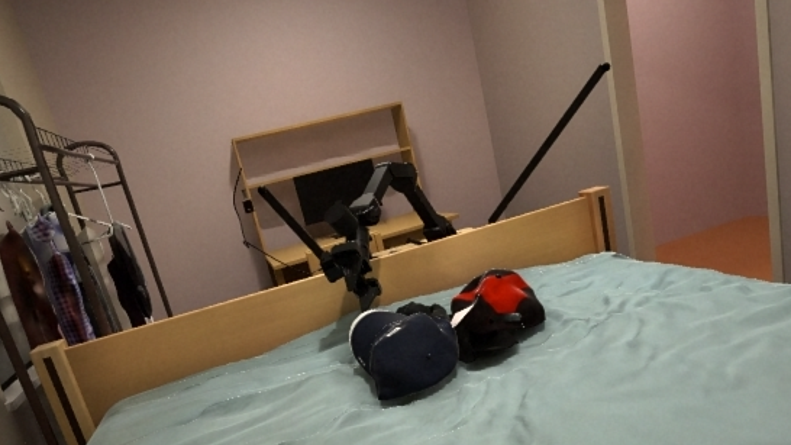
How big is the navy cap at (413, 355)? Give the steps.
Physical size ≈ 22.1 cm
Endpoints: (353, 355), (459, 355)
Apparent size = 459 - 353 = 106 px
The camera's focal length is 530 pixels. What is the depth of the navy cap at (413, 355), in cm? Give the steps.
Distance from the camera = focal length * physical size / apparent size = 530 * 22.1 / 106 = 110.5 cm
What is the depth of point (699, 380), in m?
0.812
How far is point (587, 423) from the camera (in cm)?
75.9
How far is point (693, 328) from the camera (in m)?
0.973
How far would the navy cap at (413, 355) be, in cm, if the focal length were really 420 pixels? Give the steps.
Distance from the camera = focal length * physical size / apparent size = 420 * 22.1 / 106 = 87.6 cm
